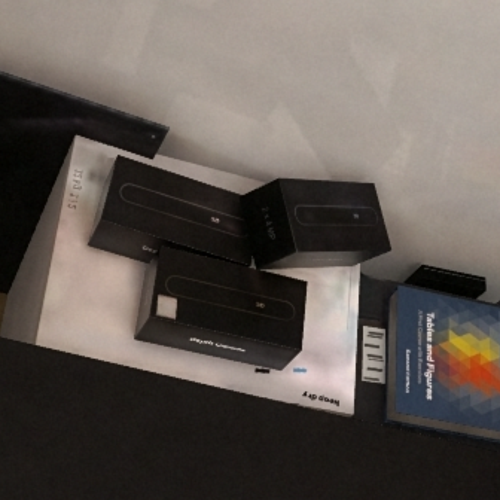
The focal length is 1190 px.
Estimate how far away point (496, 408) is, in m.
1.727
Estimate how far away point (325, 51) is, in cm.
146.4
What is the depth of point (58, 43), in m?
1.503
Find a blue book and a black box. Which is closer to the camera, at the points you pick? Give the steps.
Blue book: at (499, 377), depth: about 175.6 cm
Black box: at (201, 302), depth: about 149.0 cm
Comparison: 149.0 < 175.6
Closer: black box
